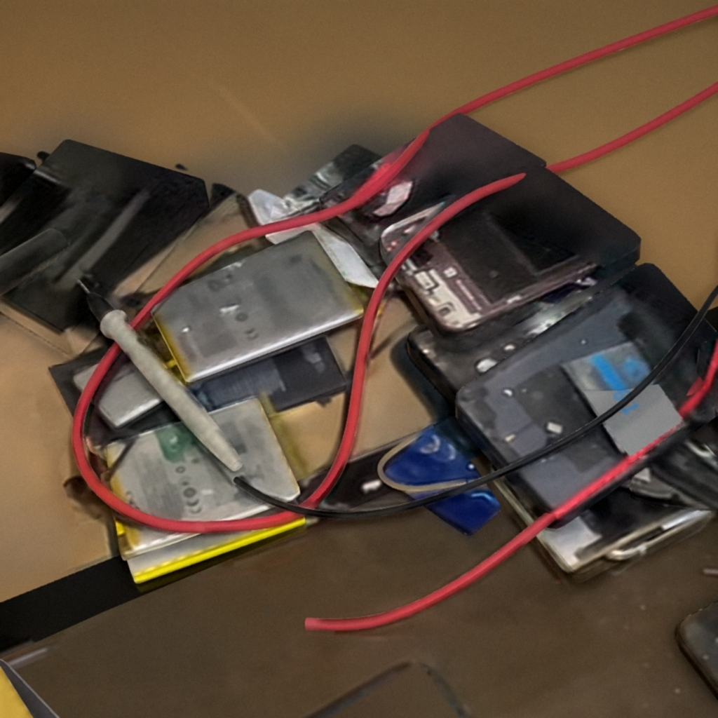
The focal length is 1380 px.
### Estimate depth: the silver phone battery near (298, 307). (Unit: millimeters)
636 mm, roughly.

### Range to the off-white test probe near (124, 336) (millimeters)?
624 mm, roughly.

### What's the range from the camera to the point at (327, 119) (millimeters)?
I'd say 770 mm.

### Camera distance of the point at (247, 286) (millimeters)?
It's 647 mm away.

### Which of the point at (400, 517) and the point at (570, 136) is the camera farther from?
The point at (570, 136), it's more distant.

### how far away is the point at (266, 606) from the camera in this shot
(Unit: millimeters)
547 mm from the camera.

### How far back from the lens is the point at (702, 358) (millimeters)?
Around 560 mm.

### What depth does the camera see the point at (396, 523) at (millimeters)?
It's roughly 569 mm from the lens.

